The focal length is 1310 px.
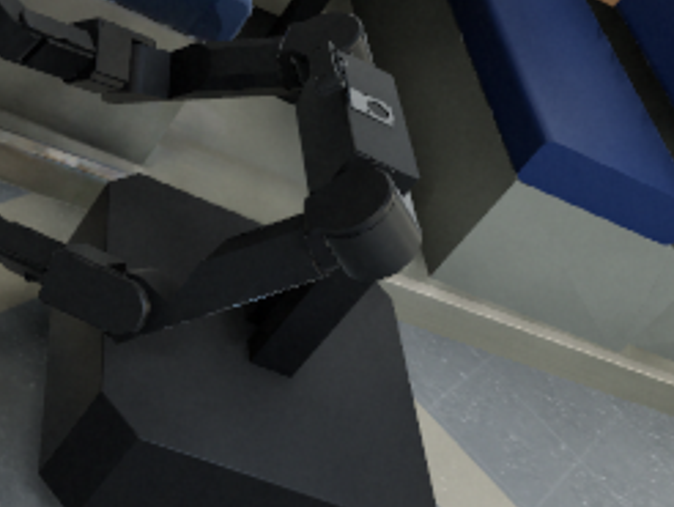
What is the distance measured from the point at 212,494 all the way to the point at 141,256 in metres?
0.419

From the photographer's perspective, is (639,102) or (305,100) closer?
(305,100)

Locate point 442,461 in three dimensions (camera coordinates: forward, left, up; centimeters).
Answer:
(267.0, -20.8, -41.3)

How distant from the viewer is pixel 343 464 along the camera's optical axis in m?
2.095

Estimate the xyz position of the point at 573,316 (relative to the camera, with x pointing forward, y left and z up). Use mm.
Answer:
(3094, -546, -144)

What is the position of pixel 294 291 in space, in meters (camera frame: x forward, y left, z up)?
(2.081, 0.068, -0.060)

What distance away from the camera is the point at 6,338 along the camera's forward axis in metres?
2.199

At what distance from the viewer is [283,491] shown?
1.989 m

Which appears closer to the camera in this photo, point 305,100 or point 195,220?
point 305,100

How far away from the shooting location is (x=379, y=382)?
7.550ft

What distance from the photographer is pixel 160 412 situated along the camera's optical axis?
193.1cm

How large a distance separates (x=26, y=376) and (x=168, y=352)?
293 mm

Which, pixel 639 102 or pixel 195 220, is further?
pixel 639 102

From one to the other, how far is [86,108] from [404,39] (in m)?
1.171

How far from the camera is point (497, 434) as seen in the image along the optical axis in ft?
9.346

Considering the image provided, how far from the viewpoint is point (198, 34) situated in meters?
2.393

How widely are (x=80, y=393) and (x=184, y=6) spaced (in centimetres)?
77.1

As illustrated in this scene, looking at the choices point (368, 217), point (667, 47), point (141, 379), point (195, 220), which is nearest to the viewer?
point (368, 217)

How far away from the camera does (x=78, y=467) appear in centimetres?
194.8

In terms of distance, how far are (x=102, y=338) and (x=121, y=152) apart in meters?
0.683

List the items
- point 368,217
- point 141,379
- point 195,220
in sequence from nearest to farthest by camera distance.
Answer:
1. point 368,217
2. point 141,379
3. point 195,220

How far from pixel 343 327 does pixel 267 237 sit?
0.590 m

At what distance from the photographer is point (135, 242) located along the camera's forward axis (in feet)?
7.120
